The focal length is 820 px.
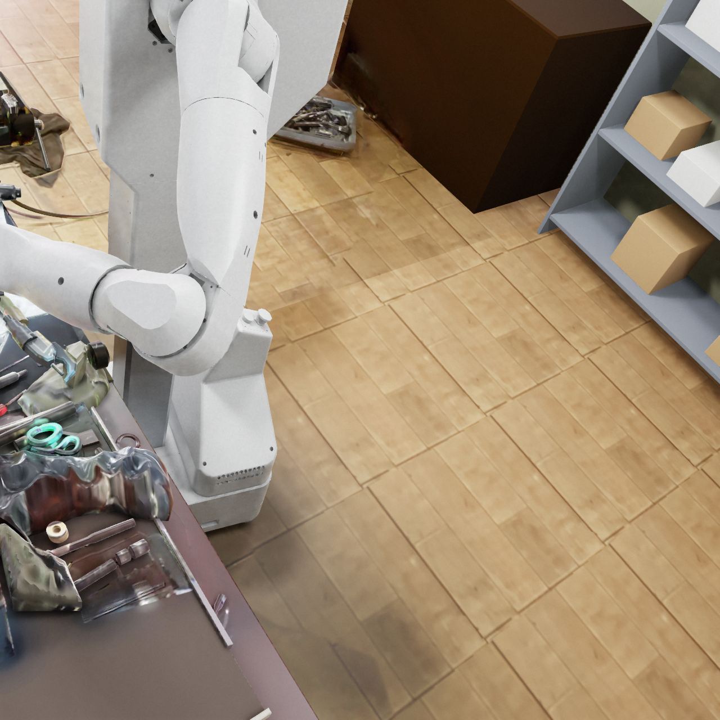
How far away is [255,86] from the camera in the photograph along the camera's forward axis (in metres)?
1.08

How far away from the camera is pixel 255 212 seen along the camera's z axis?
1.03m

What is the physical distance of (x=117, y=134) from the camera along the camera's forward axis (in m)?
1.34

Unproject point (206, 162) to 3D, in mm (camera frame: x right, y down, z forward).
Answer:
(-190, -245, 1014)

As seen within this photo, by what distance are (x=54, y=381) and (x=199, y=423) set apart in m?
0.70

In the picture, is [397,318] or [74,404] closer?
[74,404]

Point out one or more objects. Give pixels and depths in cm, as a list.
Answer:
- long grey metallic cylinder [64,408]: 130.8 cm
- teal scissors [43,443]: 126.3 cm
- crumpled grey-green cloth [27,583]: 107.7 cm

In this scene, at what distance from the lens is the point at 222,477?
2086 millimetres

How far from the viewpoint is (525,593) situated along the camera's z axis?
2.49 meters

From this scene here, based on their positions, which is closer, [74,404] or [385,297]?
[74,404]

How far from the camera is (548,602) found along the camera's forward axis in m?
2.49

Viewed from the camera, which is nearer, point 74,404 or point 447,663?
point 74,404

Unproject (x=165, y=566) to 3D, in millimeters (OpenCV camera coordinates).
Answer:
(-288, 305, 1210)

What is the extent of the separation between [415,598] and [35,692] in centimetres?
147.2

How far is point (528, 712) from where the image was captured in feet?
7.40

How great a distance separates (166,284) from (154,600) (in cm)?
48.5

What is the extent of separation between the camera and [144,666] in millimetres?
1113

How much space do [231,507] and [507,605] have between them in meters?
0.89
